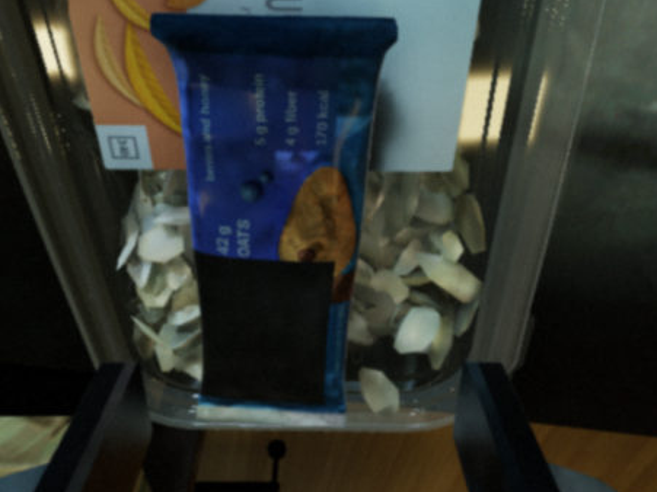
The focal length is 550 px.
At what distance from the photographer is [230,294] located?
6.02 inches

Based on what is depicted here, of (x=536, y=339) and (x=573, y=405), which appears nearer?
(x=536, y=339)

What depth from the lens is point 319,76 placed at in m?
0.116

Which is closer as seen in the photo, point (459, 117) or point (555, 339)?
point (459, 117)

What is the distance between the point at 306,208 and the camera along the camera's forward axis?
13.5cm

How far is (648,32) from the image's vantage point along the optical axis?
0.614 ft

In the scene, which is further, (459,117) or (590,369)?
(590,369)

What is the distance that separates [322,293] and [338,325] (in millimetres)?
14

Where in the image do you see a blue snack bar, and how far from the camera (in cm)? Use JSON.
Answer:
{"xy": [265, 347], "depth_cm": 16.5}

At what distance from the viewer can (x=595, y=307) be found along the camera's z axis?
0.867 ft

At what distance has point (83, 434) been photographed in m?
0.095

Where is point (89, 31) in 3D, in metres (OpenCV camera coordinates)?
(-0.053, -0.048, 0.121)

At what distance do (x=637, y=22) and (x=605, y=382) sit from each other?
0.618 ft

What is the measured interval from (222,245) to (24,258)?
0.151 meters

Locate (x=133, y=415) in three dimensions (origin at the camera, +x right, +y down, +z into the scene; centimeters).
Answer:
(-3.9, 3.4, 11.0)

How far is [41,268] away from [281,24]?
7.68 inches

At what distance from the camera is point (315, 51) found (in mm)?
111

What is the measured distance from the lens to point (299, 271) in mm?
146
